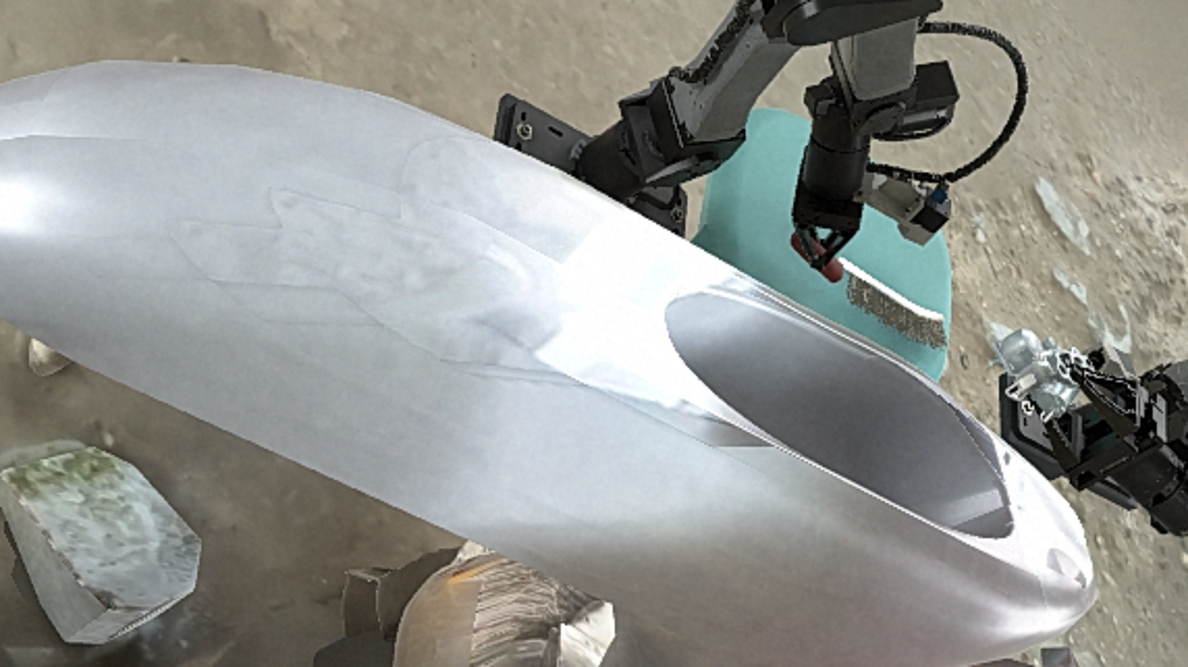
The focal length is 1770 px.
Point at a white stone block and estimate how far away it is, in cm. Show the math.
Location: (92, 505)
Edges: (27, 567), (172, 508)
Apparent span = √((172 - 27)² + (567 - 508)²) = 157 px
Physical span ≈ 13.3 cm
Distance from the camera = focal length × physical span / apparent span = 1770 × 13.3 / 157 = 149.9 cm
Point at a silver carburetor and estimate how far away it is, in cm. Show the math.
Location: (1039, 389)
Edges: (997, 340), (1075, 396)
Apparent span = √((1075 - 997)² + (396 - 340)²) = 96 px
Physical span ≈ 8.4 cm
Distance from the camera = focal length × physical span / apparent span = 1770 × 8.4 / 96 = 154.9 cm
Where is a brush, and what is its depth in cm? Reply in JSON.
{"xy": [877, 302], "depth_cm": 177.8}
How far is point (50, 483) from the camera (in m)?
1.561
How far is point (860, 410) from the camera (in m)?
1.192
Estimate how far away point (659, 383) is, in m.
0.993
